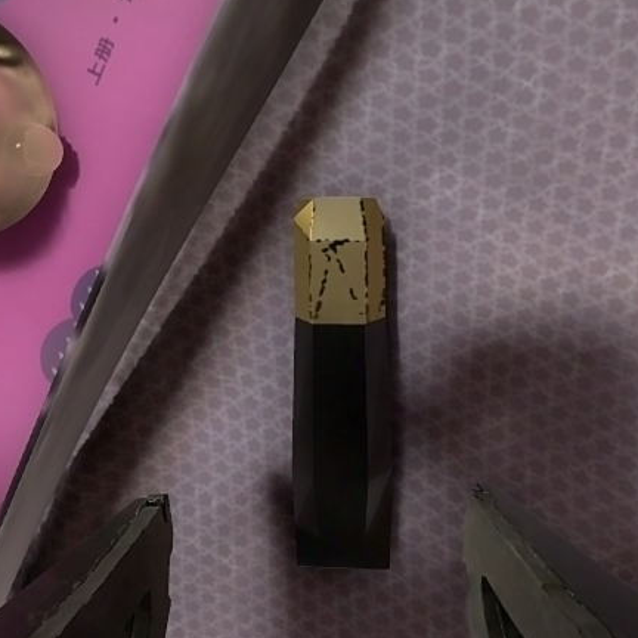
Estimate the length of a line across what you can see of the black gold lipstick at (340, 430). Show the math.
Real size ≈ 2.2 cm
Edges: (292, 430), (390, 430)
Size in the image = 390 − 292 = 98 px
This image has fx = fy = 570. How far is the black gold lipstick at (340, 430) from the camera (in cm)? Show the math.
Depth = focal length × real size ÷ size in the image = 570 × 2.2 ÷ 98 = 12.8 cm
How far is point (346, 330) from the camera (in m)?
0.12
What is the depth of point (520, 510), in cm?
8.2
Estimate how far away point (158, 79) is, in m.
0.11
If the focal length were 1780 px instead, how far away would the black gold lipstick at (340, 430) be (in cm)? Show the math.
Depth = focal length × real size ÷ size in the image = 1780 × 2.2 ÷ 98 = 40.0 cm
